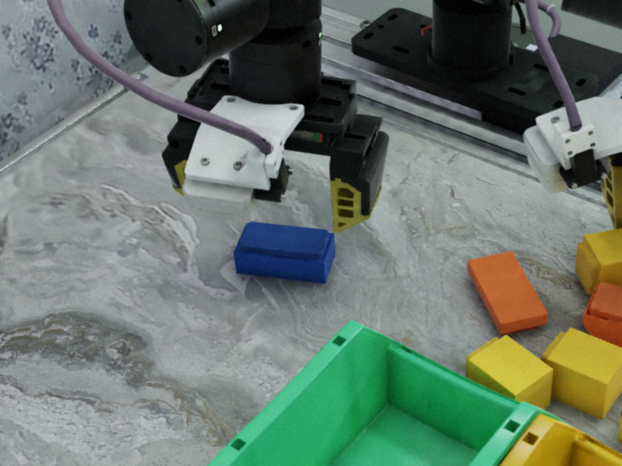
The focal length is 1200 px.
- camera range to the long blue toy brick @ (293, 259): 81 cm.
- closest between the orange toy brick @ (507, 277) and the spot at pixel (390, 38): The orange toy brick @ (507, 277).
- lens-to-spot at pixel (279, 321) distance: 80 cm.
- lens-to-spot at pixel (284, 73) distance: 72 cm.
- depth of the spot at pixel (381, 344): 70 cm.
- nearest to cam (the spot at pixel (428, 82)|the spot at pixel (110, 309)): The spot at pixel (110, 309).
